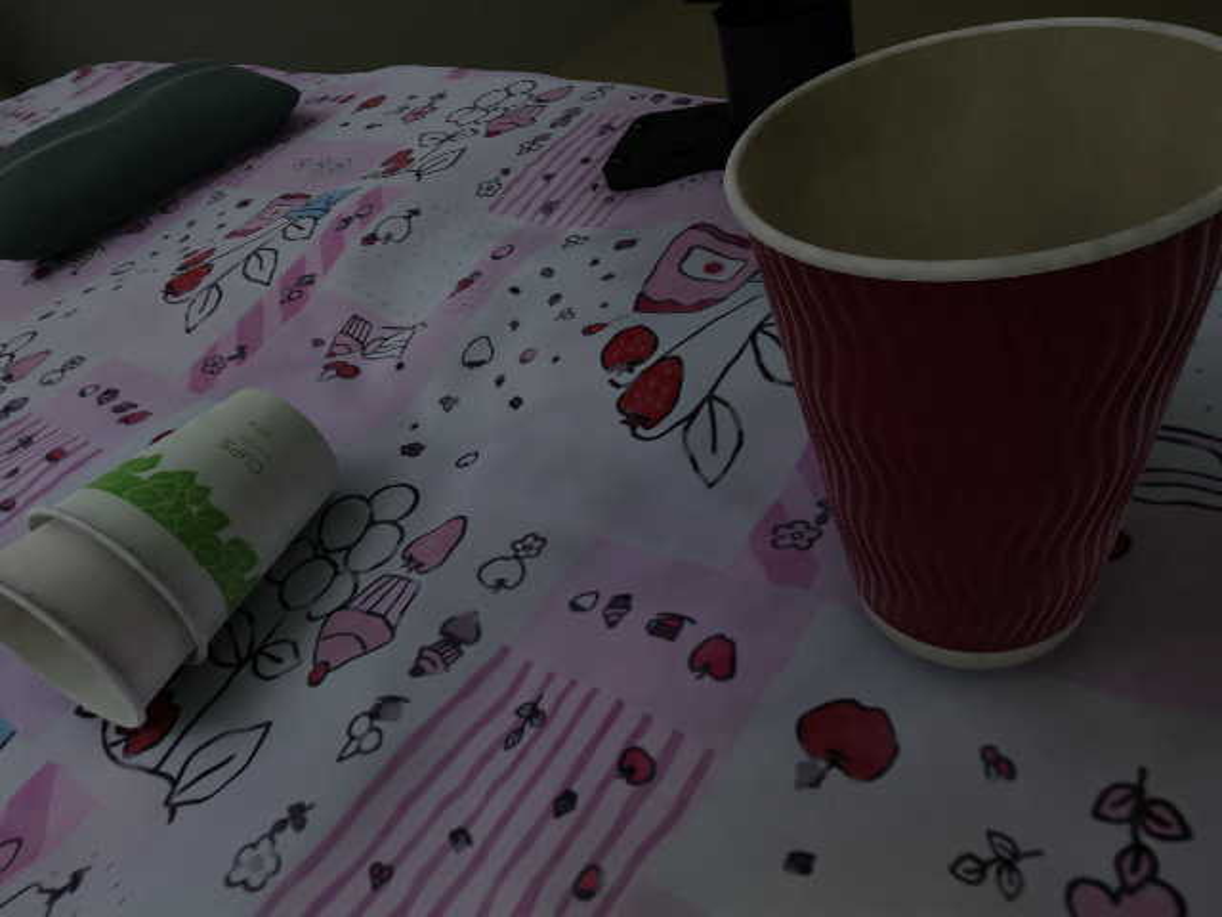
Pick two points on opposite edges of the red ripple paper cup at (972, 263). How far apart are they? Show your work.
Actual size ≈ 14.5 cm
Edges: (972, 27), (972, 668)
Apparent size = 668 - 27 = 641 px
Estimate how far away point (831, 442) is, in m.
0.175
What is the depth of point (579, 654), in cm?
25.5
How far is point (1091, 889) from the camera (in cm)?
17.4
